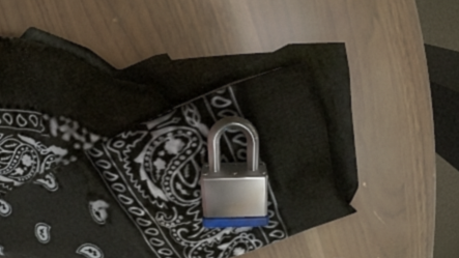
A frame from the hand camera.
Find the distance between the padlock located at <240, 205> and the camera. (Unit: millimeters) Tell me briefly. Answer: 182 millimetres, roughly.
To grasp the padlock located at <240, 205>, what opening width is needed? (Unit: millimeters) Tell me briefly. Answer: Maybe 39 millimetres.
